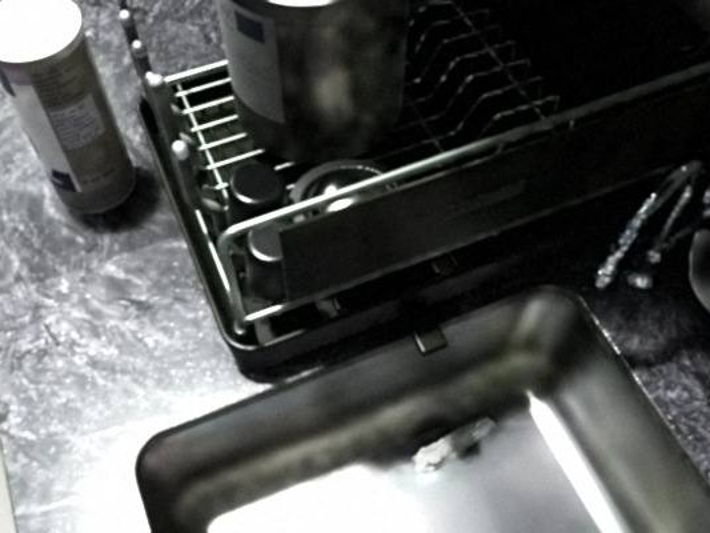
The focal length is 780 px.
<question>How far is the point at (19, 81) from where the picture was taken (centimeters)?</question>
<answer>Approx. 57.3 cm</answer>
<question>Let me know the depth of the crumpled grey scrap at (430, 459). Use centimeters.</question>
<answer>Approx. 72.0 cm</answer>
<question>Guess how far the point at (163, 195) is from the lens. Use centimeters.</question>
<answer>Approx. 72.0 cm</answer>
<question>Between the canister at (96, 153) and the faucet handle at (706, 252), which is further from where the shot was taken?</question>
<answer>The canister</answer>
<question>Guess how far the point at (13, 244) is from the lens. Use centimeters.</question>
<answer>Approx. 68.9 cm</answer>
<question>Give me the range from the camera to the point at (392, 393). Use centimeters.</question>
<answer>Approx. 72.2 cm</answer>
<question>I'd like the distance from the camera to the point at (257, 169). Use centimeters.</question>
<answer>Approx. 58.2 cm</answer>
